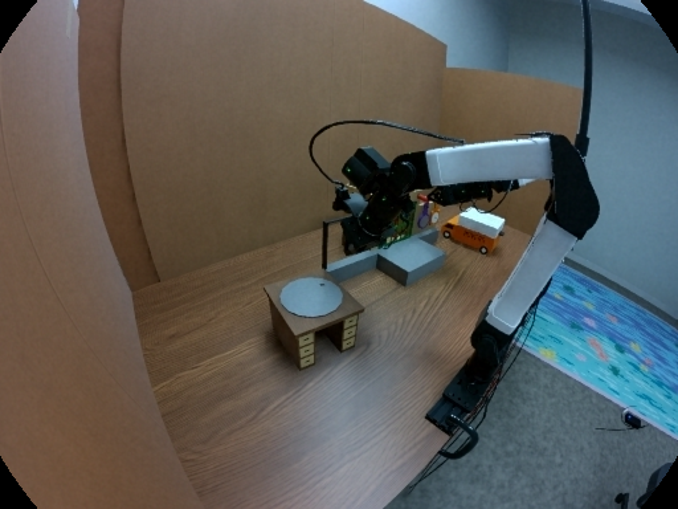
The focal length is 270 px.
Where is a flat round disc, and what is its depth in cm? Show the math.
Position in the image: (297, 302)
Endpoints: (279, 297), (342, 297)
Size in the image = 342 - 279 = 63 px
Actual size: about 12.2 cm
Distance from the camera = focal length * actual size / size in the image = 270 * 12.2 / 63 = 52.3 cm
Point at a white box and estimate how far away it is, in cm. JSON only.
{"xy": [487, 229], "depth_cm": 91.4}
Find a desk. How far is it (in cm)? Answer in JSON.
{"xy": [302, 338], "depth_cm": 45.6}
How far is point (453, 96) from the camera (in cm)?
123.2
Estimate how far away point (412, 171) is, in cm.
37.1
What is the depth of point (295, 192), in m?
0.932
